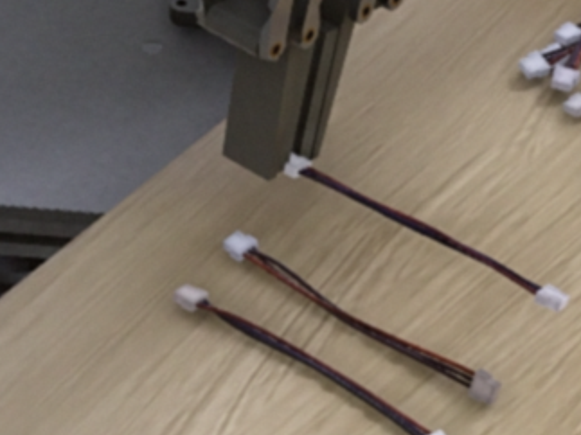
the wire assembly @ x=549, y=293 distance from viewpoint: 88.3 cm.
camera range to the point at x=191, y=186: 97.3 cm.
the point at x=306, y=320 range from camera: 92.1 cm.
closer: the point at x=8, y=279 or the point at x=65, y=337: The point at x=65, y=337.
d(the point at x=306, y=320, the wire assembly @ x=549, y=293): 9.3 cm.
